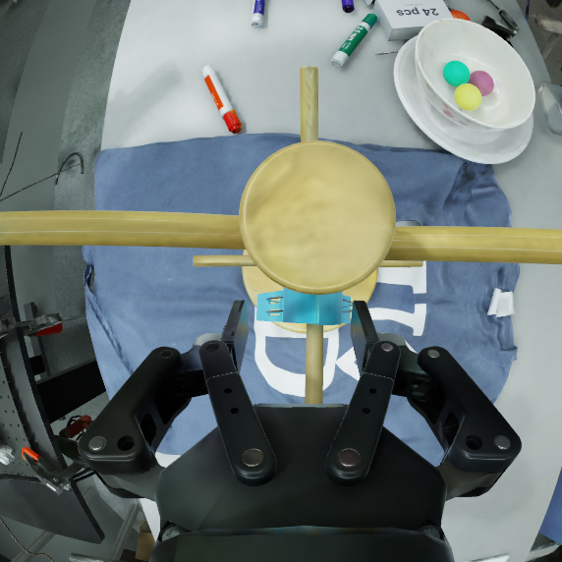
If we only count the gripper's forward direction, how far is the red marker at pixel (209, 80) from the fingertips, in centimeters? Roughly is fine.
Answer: about 31 cm
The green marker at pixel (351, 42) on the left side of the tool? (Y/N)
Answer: N
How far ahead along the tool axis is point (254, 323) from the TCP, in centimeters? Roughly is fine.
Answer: about 18 cm
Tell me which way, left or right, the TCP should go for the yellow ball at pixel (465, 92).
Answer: right
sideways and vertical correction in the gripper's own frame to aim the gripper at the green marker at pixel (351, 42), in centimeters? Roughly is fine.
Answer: 7 cm right; 23 cm up
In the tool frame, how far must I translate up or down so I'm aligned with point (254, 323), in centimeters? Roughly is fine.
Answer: 13 cm down
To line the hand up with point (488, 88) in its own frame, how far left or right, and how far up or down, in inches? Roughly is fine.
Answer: 10 in right; 7 in up
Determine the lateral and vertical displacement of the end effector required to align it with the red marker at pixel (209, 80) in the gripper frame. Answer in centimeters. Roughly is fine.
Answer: 12 cm left; 17 cm up
